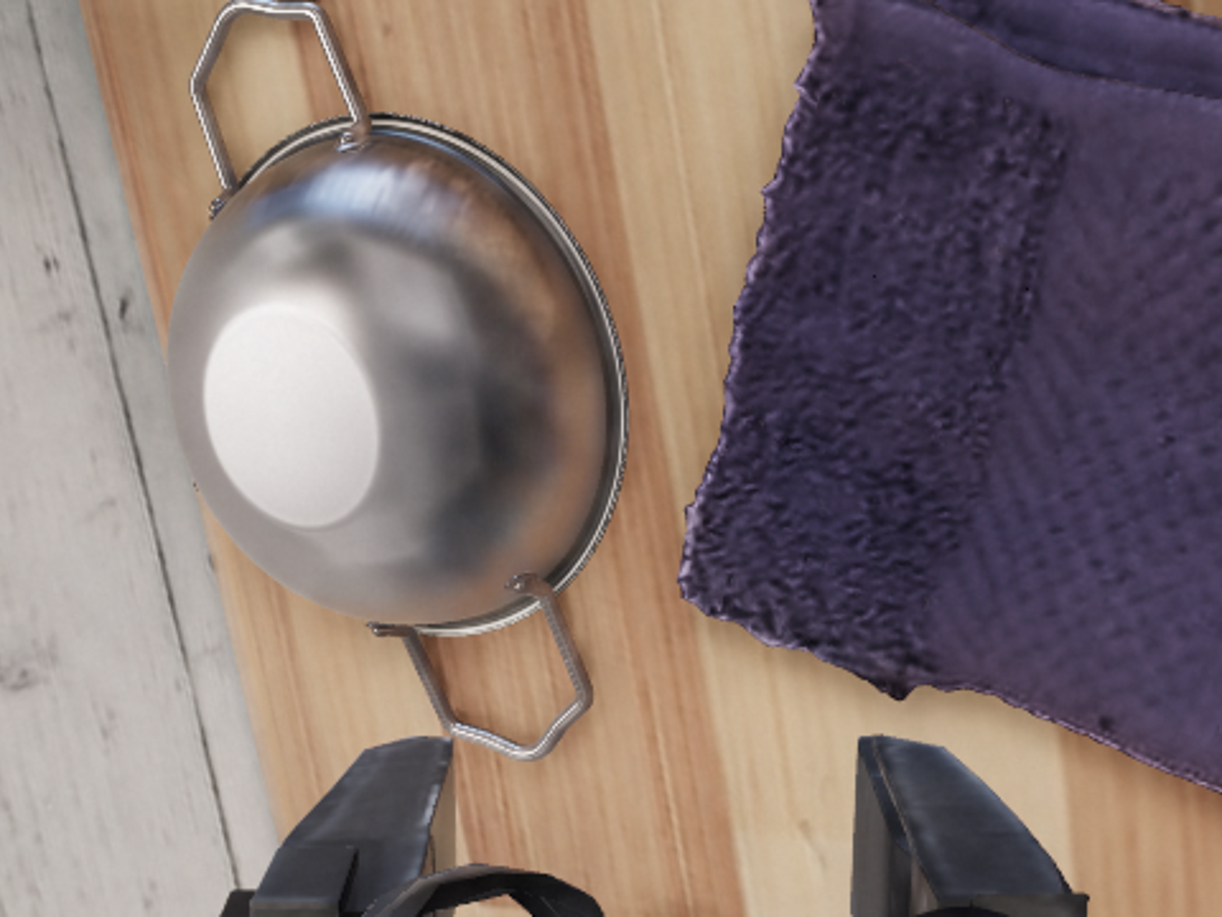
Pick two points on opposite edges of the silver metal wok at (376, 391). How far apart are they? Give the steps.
True size ≈ 8.3 cm
Edges: (239, 549), (544, 198)
Size in the image = √((544 − 239)² + (549 − 198)²) = 465 px
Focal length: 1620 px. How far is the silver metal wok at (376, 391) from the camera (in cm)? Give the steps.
Depth = focal length × true size / size in the image = 1620 × 8.3 / 465 = 28.9 cm
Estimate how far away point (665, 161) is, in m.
0.26
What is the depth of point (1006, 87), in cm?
21.9
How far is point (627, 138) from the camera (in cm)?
26.3
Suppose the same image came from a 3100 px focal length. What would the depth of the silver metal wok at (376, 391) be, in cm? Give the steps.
Depth = focal length × true size / size in the image = 3100 × 8.3 / 465 = 55.3 cm
